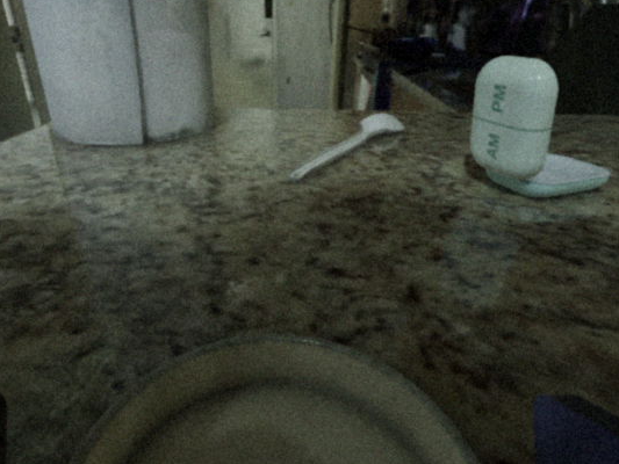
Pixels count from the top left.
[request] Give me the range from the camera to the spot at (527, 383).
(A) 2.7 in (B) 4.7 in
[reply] (B) 4.7 in
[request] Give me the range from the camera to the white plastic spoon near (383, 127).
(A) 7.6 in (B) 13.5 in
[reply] (B) 13.5 in
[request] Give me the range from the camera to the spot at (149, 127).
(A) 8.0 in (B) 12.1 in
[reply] (B) 12.1 in
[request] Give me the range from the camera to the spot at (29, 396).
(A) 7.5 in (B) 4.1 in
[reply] (B) 4.1 in
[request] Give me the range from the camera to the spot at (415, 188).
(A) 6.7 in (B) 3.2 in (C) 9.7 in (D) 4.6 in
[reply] (C) 9.7 in
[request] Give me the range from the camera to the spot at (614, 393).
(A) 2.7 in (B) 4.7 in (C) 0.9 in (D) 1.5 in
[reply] (B) 4.7 in
